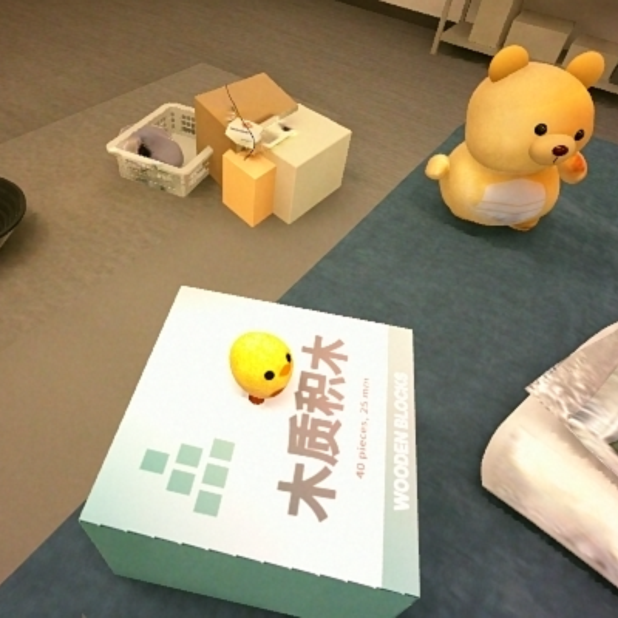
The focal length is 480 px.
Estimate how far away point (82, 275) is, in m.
1.49
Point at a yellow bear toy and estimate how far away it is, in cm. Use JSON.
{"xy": [533, 141], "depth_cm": 44.0}
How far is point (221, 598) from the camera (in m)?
0.29
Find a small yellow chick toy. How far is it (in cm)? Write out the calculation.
Position in the image: (252, 351)
Edge pixels: (245, 333), (278, 393)
Span in pixels = √((278 − 245)² + (393 − 333)²) = 68 px
True span ≈ 3.8 cm
Distance from the camera = focal length × true span / span in pixels = 480 × 3.8 / 68 = 26.8 cm
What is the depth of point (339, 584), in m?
0.22
